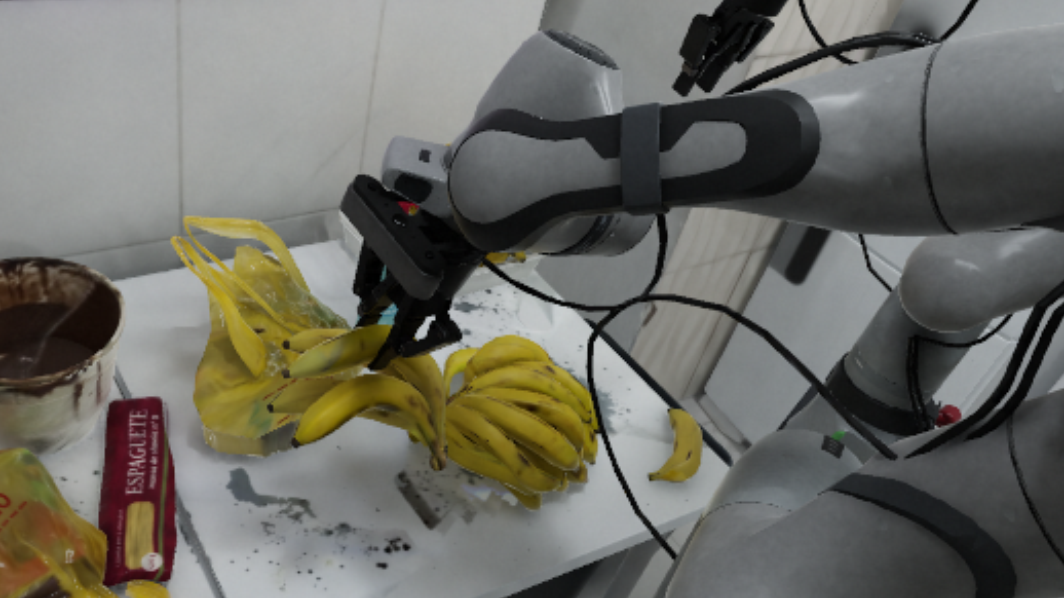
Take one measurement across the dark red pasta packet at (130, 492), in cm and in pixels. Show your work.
Actual size ≈ 8.2 cm
Edge pixels: (101, 492), (176, 492)
Size in pixels = 176 - 101 = 75 px
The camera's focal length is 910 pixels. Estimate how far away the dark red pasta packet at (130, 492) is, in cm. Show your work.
Depth = focal length · actual size / size in pixels = 910 · 8.2 / 75 = 99.5 cm
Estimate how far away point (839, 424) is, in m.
1.178
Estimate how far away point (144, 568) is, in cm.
94.7
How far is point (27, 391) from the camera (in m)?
0.939
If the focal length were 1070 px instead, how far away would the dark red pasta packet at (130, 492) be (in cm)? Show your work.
Depth = focal length · actual size / size in pixels = 1070 · 8.2 / 75 = 117.0 cm
